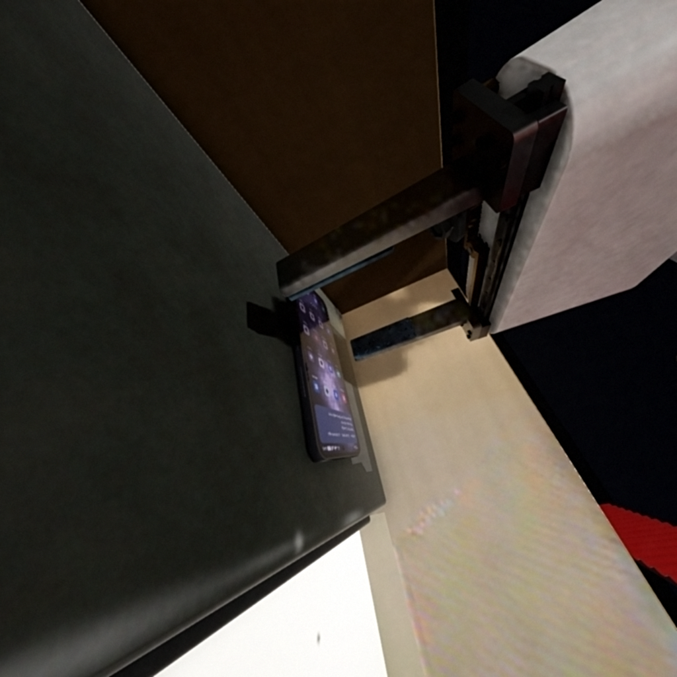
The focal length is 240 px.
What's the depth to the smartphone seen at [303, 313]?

8 inches

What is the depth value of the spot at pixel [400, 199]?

4 inches

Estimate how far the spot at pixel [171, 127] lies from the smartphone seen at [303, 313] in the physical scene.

5 inches

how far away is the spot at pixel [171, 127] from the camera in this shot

6 inches

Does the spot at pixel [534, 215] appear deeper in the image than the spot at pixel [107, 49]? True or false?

False

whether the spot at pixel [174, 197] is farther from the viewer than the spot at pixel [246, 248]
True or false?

False

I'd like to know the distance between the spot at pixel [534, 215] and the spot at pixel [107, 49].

8 inches

